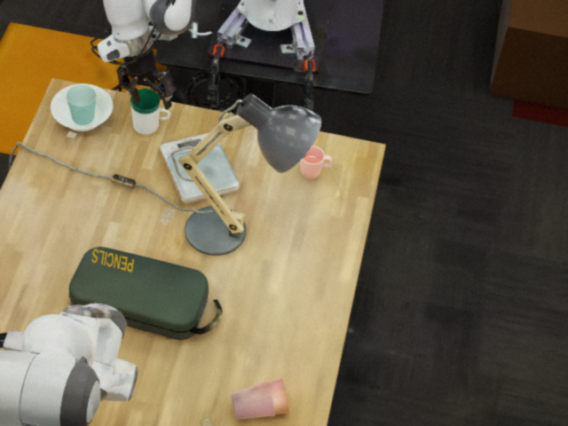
The vector from the white cup located at (x=145, y=113) to the pink cup located at (x=310, y=161) has a length of 1.4 feet.
In this image, the depth of the desk lamp located at (x=282, y=135) is roughly 8.6 feet.
The depth at the pink cup located at (x=310, y=161) is 10.3 feet.
The vector from the teal cup located at (x=82, y=97) to the dark green zip case located at (x=130, y=280) has a length of 2.0 feet.
